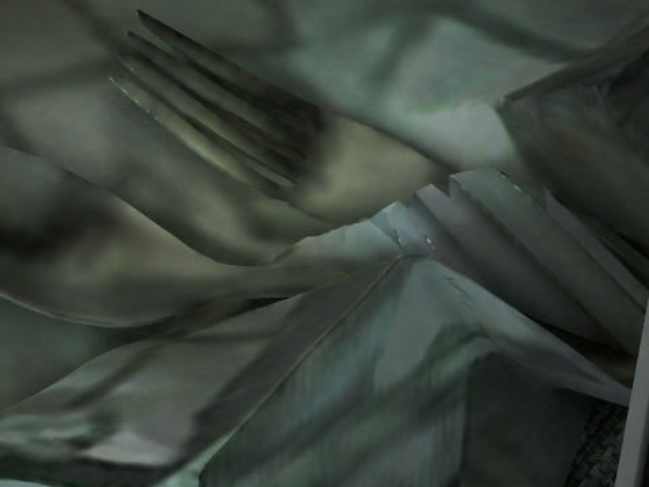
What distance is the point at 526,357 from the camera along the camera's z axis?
57.3cm

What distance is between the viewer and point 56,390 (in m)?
0.536

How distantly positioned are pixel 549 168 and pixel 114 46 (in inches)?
3.26

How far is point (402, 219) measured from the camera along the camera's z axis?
578mm

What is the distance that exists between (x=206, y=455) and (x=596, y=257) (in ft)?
0.333

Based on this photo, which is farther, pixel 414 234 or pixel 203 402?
pixel 414 234

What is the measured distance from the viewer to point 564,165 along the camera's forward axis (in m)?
0.600

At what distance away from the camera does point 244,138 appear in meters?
0.610

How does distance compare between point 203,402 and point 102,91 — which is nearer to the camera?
point 203,402

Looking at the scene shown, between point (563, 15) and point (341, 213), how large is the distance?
2.24 inches

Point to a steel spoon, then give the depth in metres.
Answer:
[131, 265], 0.574 metres

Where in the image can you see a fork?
(352,177)

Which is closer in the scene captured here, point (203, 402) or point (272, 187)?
point (203, 402)

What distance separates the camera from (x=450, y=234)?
579mm

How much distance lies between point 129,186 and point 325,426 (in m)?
0.089

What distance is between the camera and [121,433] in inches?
20.20

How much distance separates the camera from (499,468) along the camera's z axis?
57.9 centimetres

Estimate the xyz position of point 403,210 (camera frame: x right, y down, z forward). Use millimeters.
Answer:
(14, -6, 578)

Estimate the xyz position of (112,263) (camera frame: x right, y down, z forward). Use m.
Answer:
(-0.036, 0.003, 0.574)
